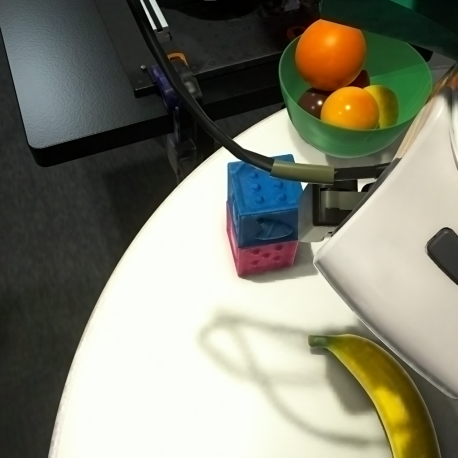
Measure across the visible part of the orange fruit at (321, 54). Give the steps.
Actual size ≈ 6.9 cm
Edges: (296, 48), (363, 65)
Apparent size = √((363 - 296)² + (65 - 48)²) = 69 px
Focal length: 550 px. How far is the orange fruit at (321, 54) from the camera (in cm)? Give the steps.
Depth = focal length × actual size / apparent size = 550 × 6.9 / 69 = 55.0 cm
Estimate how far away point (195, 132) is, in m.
0.75
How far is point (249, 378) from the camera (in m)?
0.47
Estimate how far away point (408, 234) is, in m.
0.16
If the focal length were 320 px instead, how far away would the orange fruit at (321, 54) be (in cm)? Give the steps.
Depth = focal length × actual size / apparent size = 320 × 6.9 / 69 = 32.0 cm
